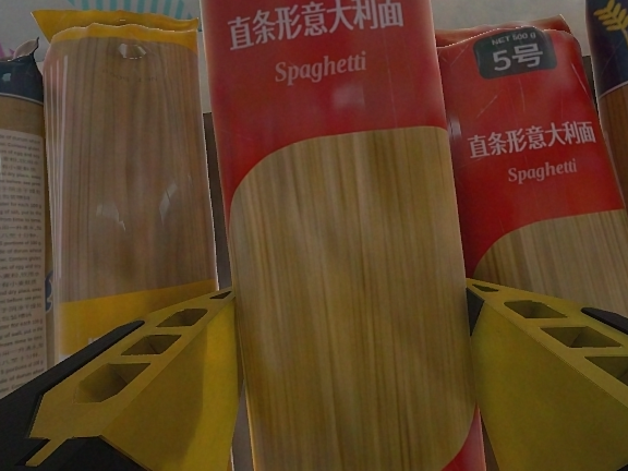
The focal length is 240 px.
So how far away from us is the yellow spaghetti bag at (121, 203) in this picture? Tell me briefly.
Estimated at 10.8cm.
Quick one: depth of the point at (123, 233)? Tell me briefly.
About 10.5cm.
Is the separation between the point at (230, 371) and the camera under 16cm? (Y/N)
Y
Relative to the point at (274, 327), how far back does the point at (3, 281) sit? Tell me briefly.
Just about 4.0cm.
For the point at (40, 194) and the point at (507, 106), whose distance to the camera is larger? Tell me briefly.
I'd go with the point at (40, 194).
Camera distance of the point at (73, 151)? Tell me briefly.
It's roughly 11.0cm from the lens.
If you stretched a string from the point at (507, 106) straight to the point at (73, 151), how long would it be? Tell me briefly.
18.8cm or so.
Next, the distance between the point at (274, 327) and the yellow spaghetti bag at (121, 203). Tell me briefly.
It comes to 8.6cm.
